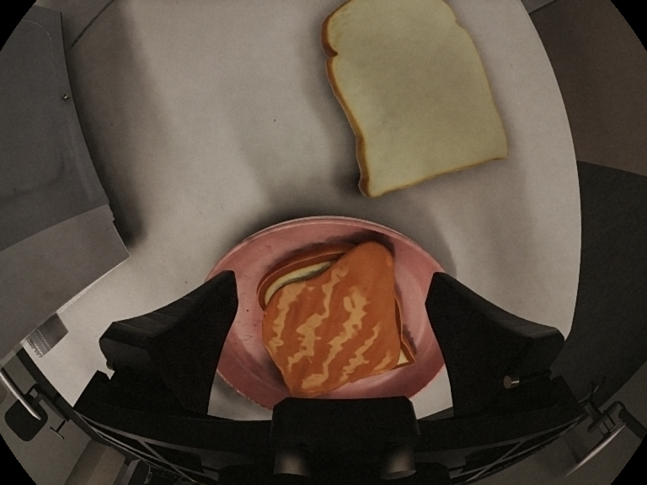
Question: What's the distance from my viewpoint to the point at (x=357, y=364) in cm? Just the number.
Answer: 20.0

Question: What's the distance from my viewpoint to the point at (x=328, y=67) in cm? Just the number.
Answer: 13.1

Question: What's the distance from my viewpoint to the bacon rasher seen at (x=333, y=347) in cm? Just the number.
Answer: 19.3

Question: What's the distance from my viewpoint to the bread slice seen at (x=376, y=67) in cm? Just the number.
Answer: 12.7

